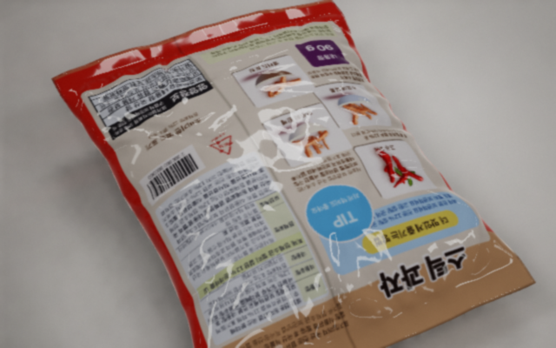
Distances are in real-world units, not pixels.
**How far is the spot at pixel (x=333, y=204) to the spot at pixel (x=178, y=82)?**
about 0.111m

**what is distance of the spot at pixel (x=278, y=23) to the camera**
about 0.634m

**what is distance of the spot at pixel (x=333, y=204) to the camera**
about 0.529m

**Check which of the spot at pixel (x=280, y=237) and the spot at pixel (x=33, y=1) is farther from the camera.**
the spot at pixel (x=33, y=1)

